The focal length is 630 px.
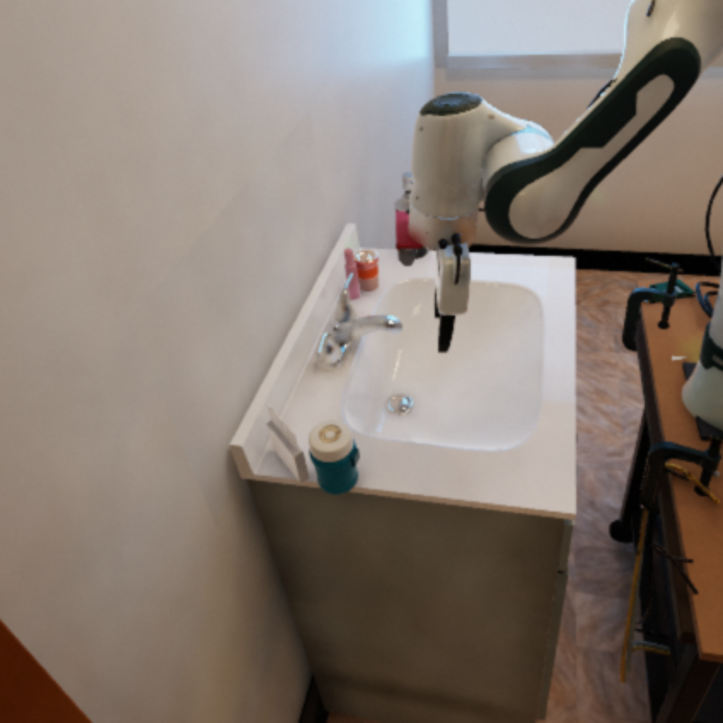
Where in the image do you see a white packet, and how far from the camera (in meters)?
(292, 459), 0.889 meters

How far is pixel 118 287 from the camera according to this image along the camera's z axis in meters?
0.645

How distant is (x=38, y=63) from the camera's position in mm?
510

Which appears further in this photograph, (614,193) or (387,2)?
(614,193)

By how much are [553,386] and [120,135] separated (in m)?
0.711

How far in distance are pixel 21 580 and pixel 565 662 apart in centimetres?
130.6

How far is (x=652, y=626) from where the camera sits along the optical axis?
4.563 feet

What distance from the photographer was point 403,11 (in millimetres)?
1686

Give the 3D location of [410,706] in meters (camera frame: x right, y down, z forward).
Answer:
(0.104, 0.704, 1.376)

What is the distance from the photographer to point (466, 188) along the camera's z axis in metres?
0.722

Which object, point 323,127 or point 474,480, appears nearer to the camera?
point 474,480

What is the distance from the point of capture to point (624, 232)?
247.2 cm

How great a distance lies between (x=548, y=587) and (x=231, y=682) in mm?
499

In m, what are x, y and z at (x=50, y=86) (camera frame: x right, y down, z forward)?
(-0.261, -0.232, 0.525)

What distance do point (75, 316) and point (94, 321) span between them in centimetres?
2.6

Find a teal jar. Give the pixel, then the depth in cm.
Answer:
(347, 476), 87.2 cm

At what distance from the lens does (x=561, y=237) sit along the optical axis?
2.560 m

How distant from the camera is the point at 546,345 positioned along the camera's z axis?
1.067 metres

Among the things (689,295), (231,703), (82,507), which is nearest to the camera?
(82,507)

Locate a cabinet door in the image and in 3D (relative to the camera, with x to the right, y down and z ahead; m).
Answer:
(555,626), at (0.308, 0.414, 1.027)
